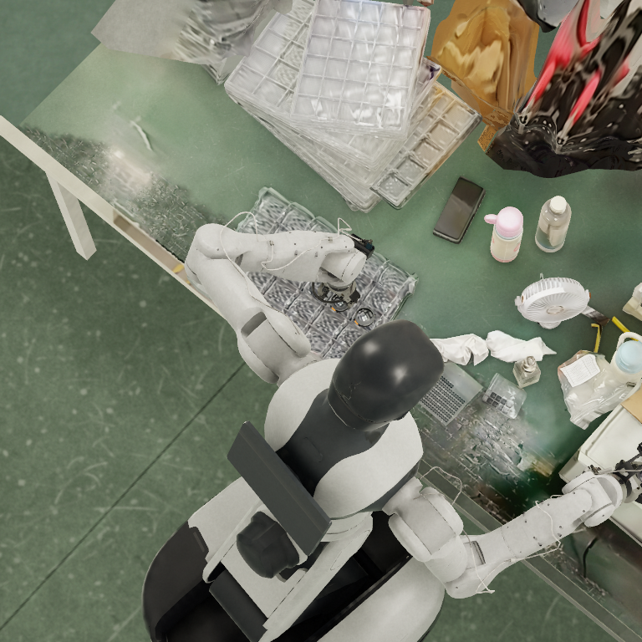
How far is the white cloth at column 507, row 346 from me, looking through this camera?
around 4.4 meters
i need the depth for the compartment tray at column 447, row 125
around 4.5 meters
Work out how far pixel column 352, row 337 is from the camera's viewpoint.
around 4.4 meters
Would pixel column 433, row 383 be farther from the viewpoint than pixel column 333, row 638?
no
